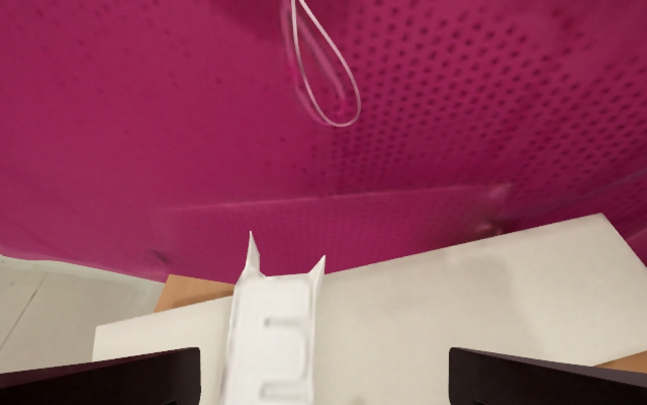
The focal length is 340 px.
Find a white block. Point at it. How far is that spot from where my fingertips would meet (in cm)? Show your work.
Where the fingertips would meet: at (324, 372), depth: about 9.0 cm
White block: at (257, 342), depth: about 12.6 cm
Ahead = object depth - fingertip depth = 12.6 - 9.0 = 3.6 cm
Right of the fingertips: about -2.5 cm
Down from the fingertips: about 0.7 cm
Straight-line distance = sqrt(ahead^2 + right^2 + down^2) = sqrt(3.6^2 + (-2.5)^2 + 0.7^2) = 4.4 cm
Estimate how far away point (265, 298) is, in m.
0.135
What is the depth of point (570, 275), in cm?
16.8
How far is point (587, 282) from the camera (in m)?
0.167
